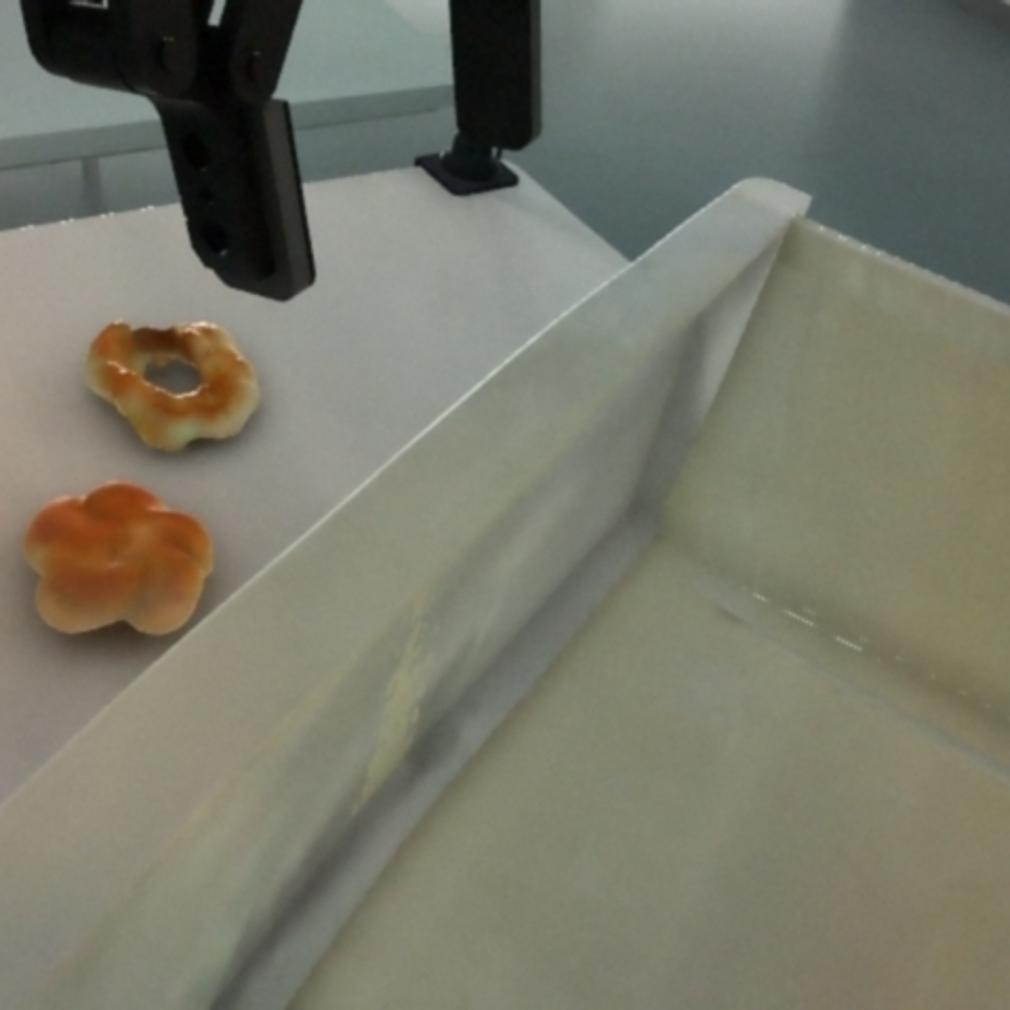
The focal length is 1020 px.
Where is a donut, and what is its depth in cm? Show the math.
Position in the image: (226, 386)
Endpoints: (88, 386), (258, 386)
Size in pixels = 258 - 88 = 170 px
True size ≈ 9.9 cm
Distance = focal length * true size / size in pixels = 1020 * 9.9 / 170 = 59.4 cm
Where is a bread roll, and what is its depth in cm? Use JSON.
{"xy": [142, 571], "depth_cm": 50.0}
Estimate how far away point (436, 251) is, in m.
0.81
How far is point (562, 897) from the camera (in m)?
0.30
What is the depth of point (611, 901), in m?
0.30
